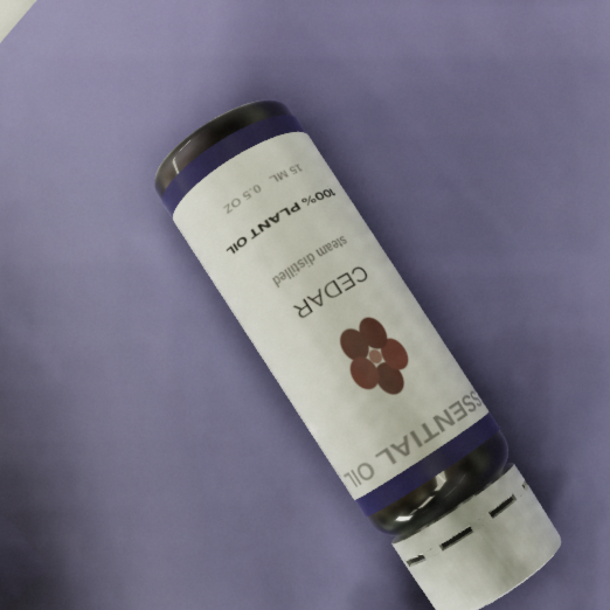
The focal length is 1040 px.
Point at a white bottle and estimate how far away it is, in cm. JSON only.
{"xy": [288, 265], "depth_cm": 14.4}
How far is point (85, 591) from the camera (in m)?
0.184
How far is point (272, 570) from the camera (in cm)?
17.6
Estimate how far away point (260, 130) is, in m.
0.147
